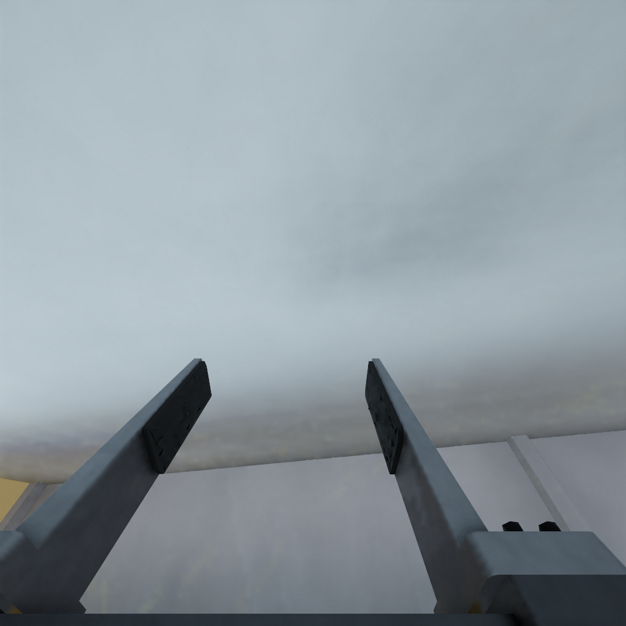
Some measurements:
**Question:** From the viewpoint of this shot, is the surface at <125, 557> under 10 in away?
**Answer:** no

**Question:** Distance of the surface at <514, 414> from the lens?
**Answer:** 17.1 in

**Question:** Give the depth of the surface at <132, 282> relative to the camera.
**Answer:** 8.0 in

